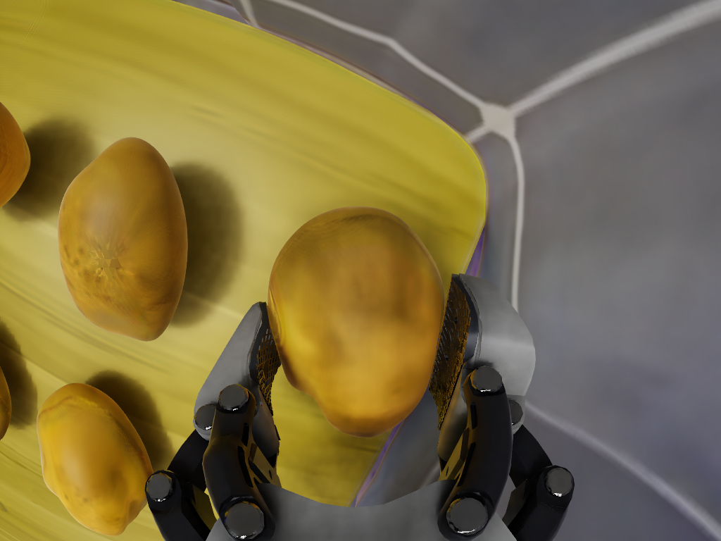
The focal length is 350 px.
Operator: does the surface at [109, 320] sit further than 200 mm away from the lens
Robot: no
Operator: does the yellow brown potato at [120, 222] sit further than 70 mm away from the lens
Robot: yes
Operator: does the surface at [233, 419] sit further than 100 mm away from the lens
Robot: no
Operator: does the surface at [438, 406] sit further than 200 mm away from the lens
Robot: no
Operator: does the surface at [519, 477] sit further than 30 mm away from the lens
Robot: yes
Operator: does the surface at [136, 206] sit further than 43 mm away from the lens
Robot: yes
